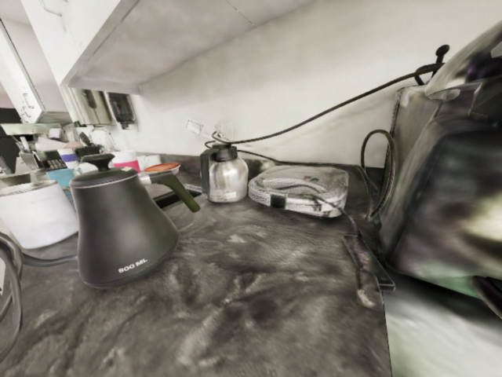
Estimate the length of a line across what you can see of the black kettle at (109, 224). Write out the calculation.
Real size ≈ 15.2 cm
Edge pixels: (103, 183), (120, 285)
Size in pixels = √((120 - 103)² + (285 - 183)²) = 103 px
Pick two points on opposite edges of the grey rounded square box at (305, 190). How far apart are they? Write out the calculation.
Real size ≈ 21.8 cm
Edge pixels: (248, 185), (347, 194)
Size in pixels = √((347 - 248)² + (194 - 185)²) = 99 px
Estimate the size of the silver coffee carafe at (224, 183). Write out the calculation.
Real size ≈ 16.2 cm
Edge pixels: (223, 150), (225, 204)
Size in pixels = √((225 - 223)² + (204 - 150)²) = 54 px
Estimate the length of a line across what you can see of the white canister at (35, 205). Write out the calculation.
Real size ≈ 15.8 cm
Edge pixels: (31, 182), (44, 246)
Size in pixels = √((44 - 31)² + (246 - 182)²) = 65 px
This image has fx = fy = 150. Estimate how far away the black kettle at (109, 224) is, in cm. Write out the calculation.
Distance from the camera = focal length × real size / size in pixels = 150 × 15.2 / 103 = 22.1 cm
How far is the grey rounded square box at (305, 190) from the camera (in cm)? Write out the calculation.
Distance from the camera = focal length × real size / size in pixels = 150 × 21.8 / 99 = 33.0 cm
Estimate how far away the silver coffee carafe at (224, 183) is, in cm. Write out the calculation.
Distance from the camera = focal length × real size / size in pixels = 150 × 16.2 / 54 = 45.0 cm
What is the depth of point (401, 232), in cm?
20.7
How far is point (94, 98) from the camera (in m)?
1.176
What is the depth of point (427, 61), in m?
0.317
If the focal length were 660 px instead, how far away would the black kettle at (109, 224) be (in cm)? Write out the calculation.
Distance from the camera = focal length × real size / size in pixels = 660 × 15.2 / 103 = 97.4 cm
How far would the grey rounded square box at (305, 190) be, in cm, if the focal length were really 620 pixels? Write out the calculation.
Distance from the camera = focal length × real size / size in pixels = 620 × 21.8 / 99 = 136.5 cm
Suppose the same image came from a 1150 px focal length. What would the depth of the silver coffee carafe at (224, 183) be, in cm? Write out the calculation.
Distance from the camera = focal length × real size / size in pixels = 1150 × 16.2 / 54 = 345.0 cm
